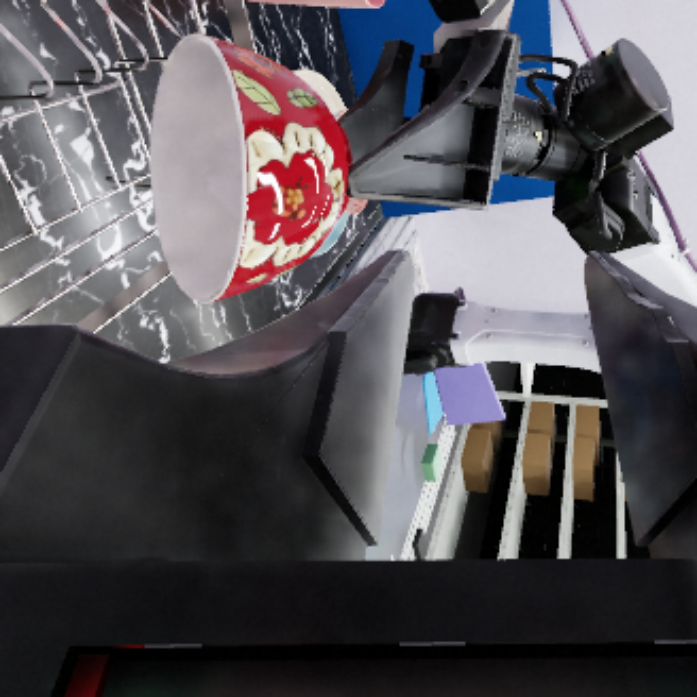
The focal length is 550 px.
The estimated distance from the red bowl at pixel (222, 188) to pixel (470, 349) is 39.1 centimeters.
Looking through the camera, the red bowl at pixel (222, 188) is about 31.5 centimeters away.
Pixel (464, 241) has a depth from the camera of 97.7 centimeters.
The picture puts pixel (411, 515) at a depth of 108.1 centimeters.
